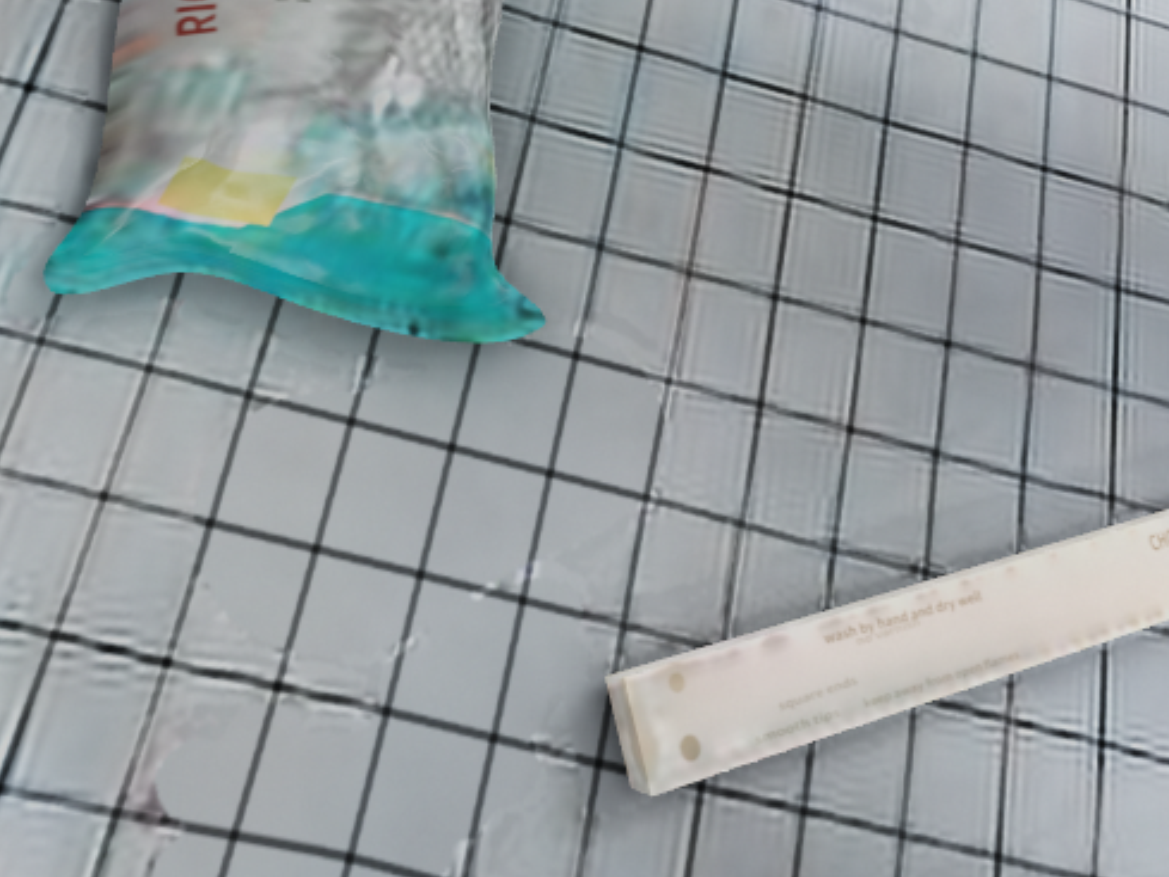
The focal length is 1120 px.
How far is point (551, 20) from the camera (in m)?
0.48
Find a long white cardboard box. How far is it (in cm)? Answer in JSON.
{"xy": [665, 730], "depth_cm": 37.6}
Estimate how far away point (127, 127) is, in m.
0.41
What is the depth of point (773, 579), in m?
0.42
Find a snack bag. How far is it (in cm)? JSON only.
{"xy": [278, 25], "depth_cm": 41.5}
